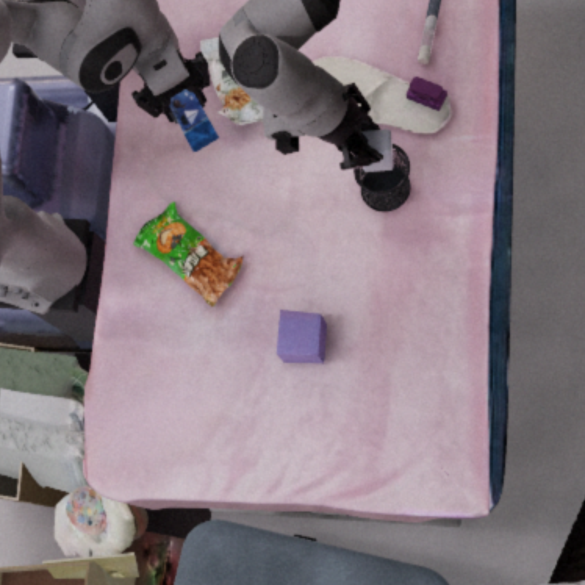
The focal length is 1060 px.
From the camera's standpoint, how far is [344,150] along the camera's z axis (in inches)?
62.41

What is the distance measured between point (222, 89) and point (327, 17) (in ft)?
1.612

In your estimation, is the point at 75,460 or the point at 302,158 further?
the point at 75,460

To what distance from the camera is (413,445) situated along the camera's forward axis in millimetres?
1729

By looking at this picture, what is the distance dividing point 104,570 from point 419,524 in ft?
2.338

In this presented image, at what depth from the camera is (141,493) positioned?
178.0cm

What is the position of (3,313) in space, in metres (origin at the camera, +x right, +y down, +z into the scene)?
(-0.635, 0.046, 2.287)

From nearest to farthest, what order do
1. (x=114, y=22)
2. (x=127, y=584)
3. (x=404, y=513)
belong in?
(x=114, y=22), (x=404, y=513), (x=127, y=584)

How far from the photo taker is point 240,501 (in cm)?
175.0

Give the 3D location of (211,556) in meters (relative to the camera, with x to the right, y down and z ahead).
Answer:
(-0.155, 0.509, 2.011)

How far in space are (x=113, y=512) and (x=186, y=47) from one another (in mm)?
983

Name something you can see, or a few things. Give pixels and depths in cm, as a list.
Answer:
- purple cube (310,329): 173.4 cm

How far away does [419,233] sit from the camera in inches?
71.72

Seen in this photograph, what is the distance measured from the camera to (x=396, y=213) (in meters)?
1.838

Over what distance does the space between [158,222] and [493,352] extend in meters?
0.625

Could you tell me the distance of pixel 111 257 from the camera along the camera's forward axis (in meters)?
1.906

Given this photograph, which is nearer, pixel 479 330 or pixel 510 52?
pixel 479 330

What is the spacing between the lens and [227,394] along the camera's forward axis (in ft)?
5.911
